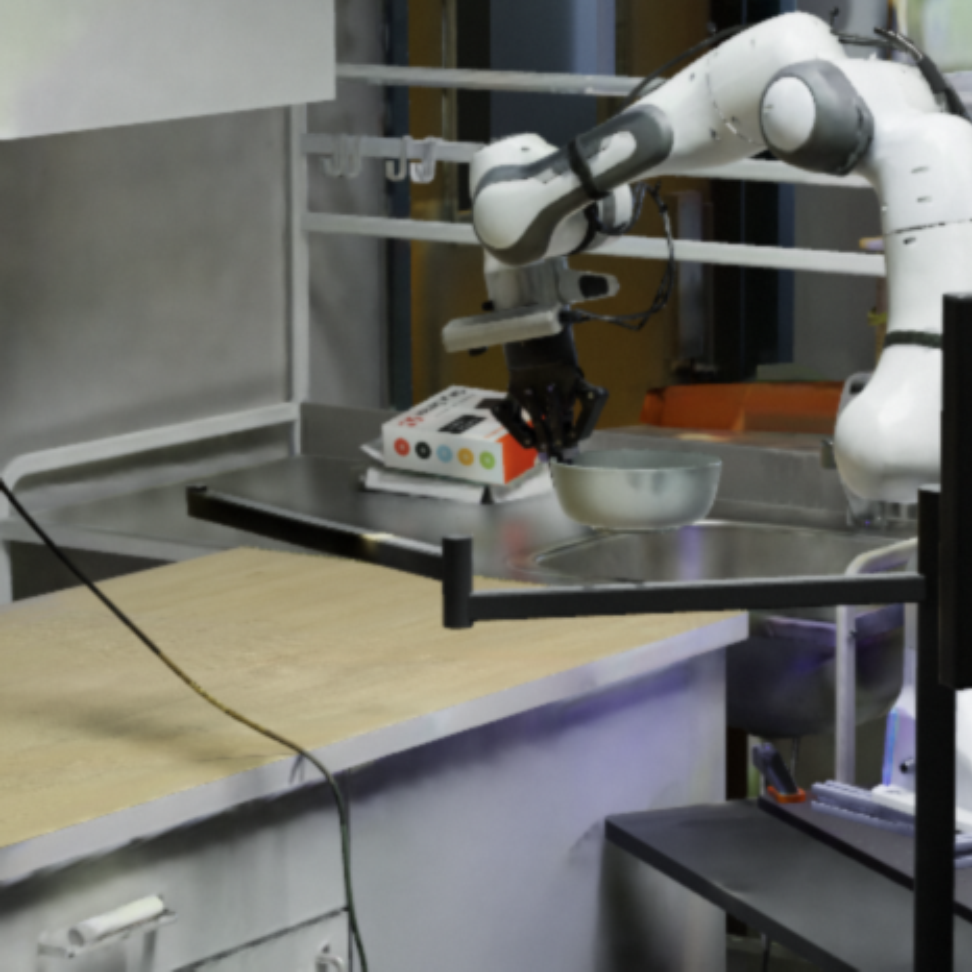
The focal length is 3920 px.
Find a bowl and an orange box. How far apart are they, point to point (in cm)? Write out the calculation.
Bowl: at (641, 478), depth ≈ 392.8 cm
Orange box: at (797, 418), depth ≈ 538.9 cm
Gap in the image plane ≈ 22.0 cm
Depth gap = 538.9 - 392.8 = 146.1 cm
Distance = √(gap in the image plane² + depth gap²) = √(22.0² + 146.1²) = 147.7 cm
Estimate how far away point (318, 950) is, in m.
3.38
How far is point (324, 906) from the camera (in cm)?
338.3
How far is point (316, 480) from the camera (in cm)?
467.9
